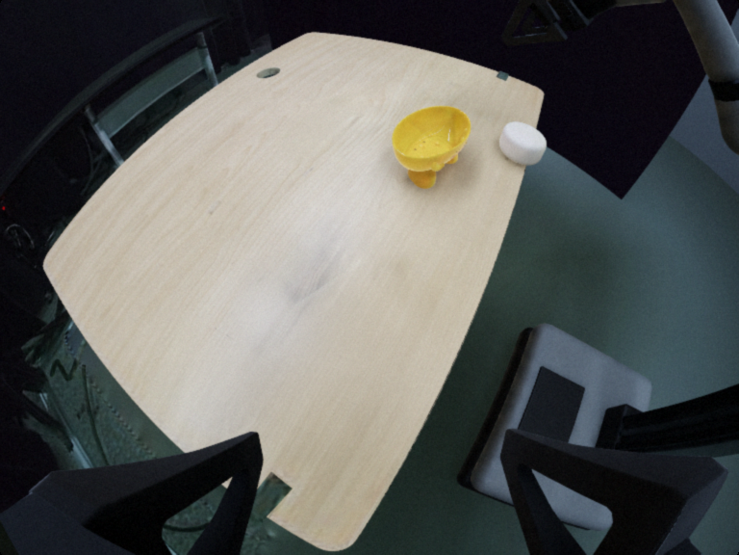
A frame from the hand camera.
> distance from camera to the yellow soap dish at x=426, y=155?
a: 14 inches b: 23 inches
a
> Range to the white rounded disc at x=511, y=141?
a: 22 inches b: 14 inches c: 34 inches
b
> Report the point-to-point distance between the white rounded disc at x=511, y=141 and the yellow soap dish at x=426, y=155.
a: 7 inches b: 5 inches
b
